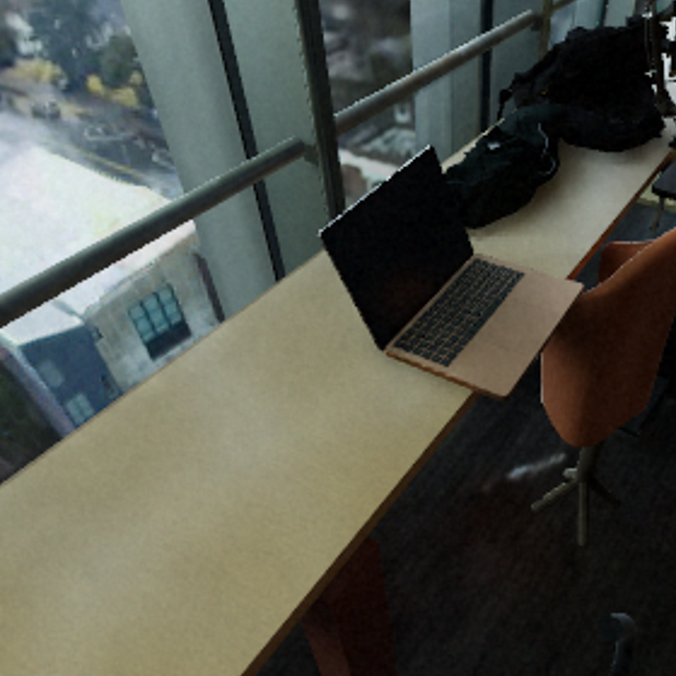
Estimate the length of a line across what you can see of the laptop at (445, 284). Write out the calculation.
True span ≈ 37.3 cm
Edges: (357, 203), (533, 365)
Span in pixels = sqrt((533 - 357)^2 + (365 - 203)^2) = 239 px
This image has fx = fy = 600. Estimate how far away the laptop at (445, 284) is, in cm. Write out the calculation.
Depth = focal length * true span / span in pixels = 600 * 37.3 / 239 = 93.6 cm
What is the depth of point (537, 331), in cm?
98.7
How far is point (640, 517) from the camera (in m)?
1.623
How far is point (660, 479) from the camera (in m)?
1.711
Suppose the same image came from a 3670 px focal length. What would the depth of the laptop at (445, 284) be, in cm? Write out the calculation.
Depth = focal length * true span / span in pixels = 3670 * 37.3 / 239 = 572.8 cm
